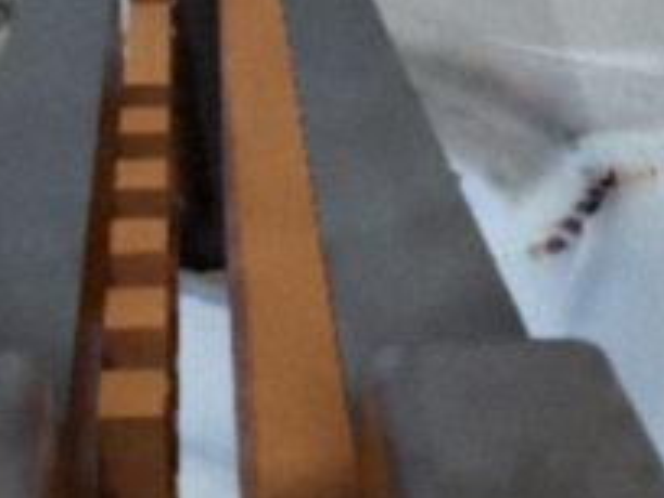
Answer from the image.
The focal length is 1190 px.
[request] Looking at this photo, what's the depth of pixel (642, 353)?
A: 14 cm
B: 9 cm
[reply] A
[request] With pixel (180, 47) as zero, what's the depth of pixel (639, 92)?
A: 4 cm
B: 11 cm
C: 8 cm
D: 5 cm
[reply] C
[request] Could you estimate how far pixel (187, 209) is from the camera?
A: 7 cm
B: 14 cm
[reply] A
